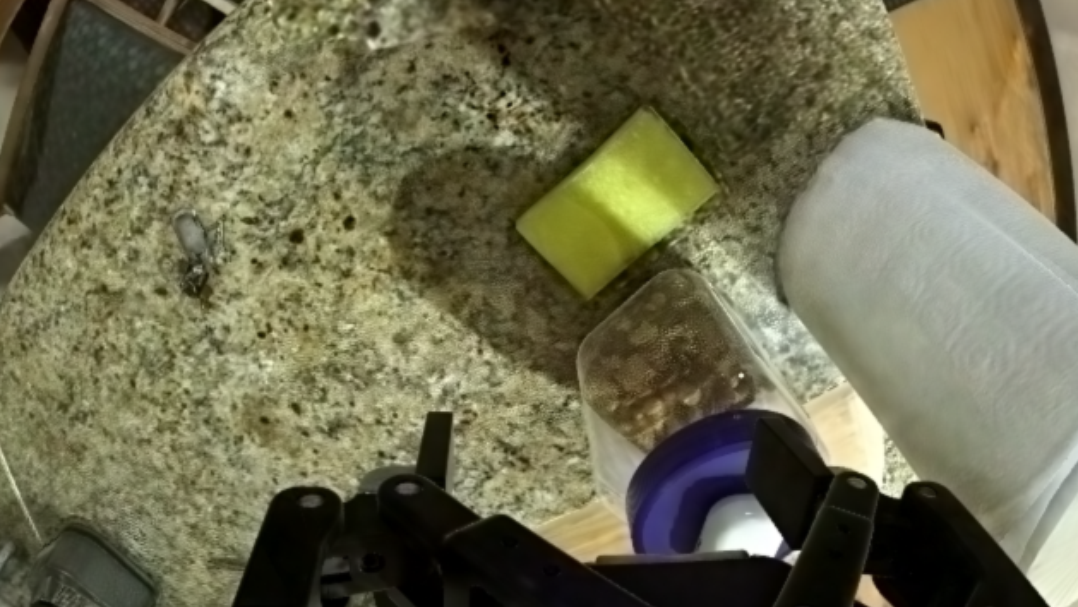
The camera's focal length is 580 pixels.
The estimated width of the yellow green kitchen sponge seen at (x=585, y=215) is 70 mm.
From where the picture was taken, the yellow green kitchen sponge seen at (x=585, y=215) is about 351 mm away.
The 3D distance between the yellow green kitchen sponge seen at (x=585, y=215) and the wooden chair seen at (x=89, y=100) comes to 725 mm.
